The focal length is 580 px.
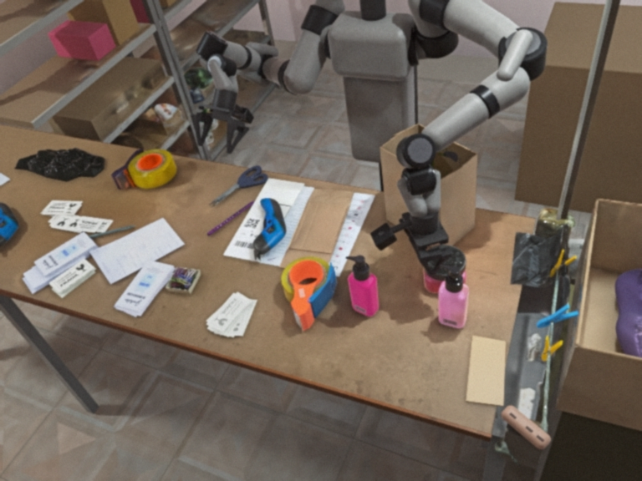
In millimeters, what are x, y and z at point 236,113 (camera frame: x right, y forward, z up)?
(-203, 1393, 306)

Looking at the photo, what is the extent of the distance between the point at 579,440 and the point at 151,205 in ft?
4.053

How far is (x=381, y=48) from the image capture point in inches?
52.33

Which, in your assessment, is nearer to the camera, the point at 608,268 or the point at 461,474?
the point at 608,268

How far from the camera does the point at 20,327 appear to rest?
1.846m

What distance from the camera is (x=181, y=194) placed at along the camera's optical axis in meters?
1.647

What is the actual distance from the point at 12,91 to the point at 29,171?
69.0cm

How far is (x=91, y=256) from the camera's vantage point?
1.514 meters

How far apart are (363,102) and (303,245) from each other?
1.325 feet

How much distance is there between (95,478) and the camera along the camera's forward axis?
2.062 meters

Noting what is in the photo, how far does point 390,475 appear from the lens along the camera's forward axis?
76.09 inches

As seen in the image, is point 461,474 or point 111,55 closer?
point 461,474

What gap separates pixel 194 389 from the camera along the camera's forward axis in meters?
2.266

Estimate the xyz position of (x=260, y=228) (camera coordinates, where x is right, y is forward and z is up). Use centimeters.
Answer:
(-15.6, 149.8, 3.1)

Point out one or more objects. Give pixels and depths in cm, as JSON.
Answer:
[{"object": "white paper sheet", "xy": [140, 240], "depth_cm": 152.7}, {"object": "dark pink pump bottle", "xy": [370, 306], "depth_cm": 123.1}, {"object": "fragile labels", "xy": [57, 207], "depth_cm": 166.9}, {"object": "black plastic parcel", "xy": [46, 165], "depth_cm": 181.7}, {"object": "white printed list sheet", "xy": [354, 217], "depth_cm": 148.3}]

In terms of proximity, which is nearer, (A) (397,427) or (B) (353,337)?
(B) (353,337)

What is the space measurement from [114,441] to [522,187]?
2.034 m

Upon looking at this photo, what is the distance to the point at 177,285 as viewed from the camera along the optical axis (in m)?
1.375
